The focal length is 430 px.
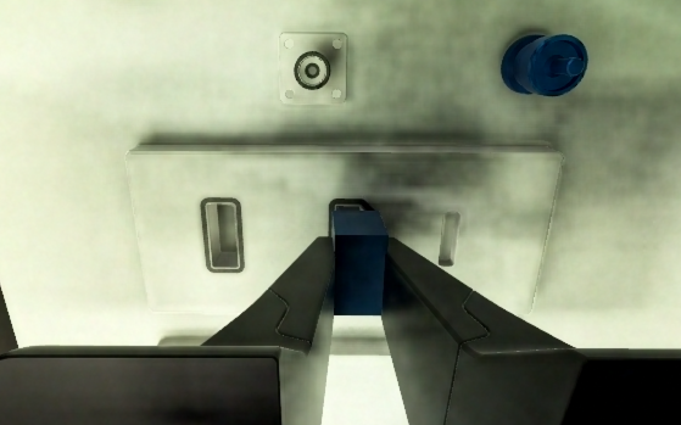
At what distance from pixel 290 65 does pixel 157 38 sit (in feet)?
0.12

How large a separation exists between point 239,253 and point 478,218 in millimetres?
68

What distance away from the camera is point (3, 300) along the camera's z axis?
0.14 metres

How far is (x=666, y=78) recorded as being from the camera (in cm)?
11.9

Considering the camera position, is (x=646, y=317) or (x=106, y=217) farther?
(x=646, y=317)

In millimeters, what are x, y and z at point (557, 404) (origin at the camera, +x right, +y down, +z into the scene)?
(20, 18, 41)

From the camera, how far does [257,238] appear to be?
4.71 inches

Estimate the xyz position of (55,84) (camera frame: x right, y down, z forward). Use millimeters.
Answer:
(-77, -35, 111)

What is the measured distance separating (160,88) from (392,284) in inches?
3.16

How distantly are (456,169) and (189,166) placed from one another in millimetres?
71

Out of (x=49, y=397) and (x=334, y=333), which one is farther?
(x=334, y=333)

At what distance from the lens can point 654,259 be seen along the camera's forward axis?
138 mm

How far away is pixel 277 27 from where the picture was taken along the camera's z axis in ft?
0.36

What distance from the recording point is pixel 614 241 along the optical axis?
0.444ft

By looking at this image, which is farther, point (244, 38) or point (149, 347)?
point (244, 38)

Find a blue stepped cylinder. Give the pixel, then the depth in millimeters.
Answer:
(546, 57), 103 millimeters

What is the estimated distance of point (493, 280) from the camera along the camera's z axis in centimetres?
12.8

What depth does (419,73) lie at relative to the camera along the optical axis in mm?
115
